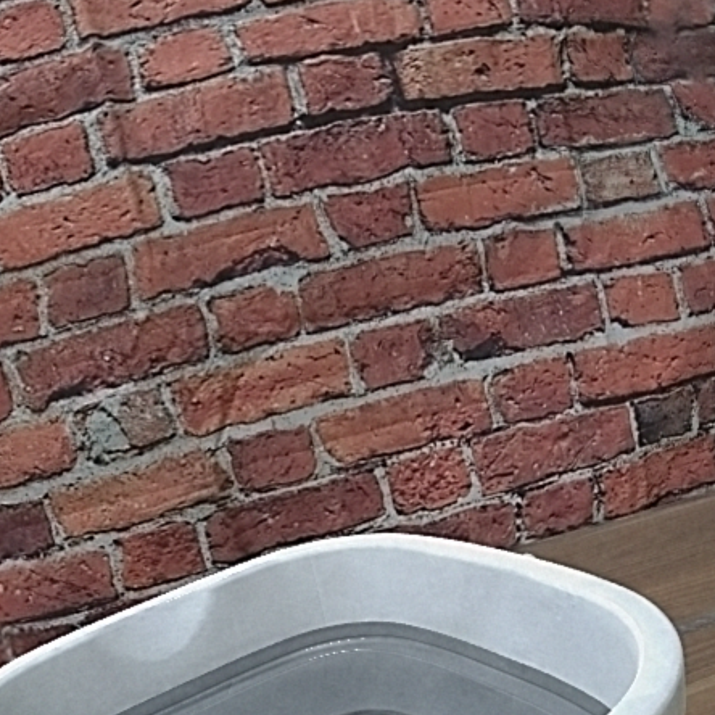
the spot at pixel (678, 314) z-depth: 0.853m.
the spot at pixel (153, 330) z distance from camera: 0.753m.
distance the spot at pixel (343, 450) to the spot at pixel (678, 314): 0.409m.
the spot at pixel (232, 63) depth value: 0.756m.
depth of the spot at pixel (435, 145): 0.796m.
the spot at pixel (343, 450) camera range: 0.807m.
